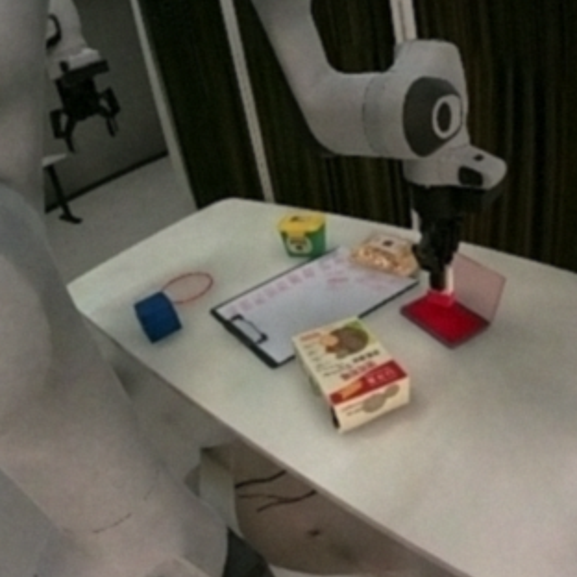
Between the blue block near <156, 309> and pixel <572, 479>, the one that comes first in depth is pixel <572, 479>.
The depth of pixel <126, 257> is 111.7 centimeters.
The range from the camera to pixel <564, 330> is 58.0 centimeters.
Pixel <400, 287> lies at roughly 74.4 centimeters from the camera.
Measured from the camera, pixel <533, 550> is 32.5 centimeters away.
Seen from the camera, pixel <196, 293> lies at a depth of 87.2 centimeters.
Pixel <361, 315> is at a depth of 69.7 centimeters.
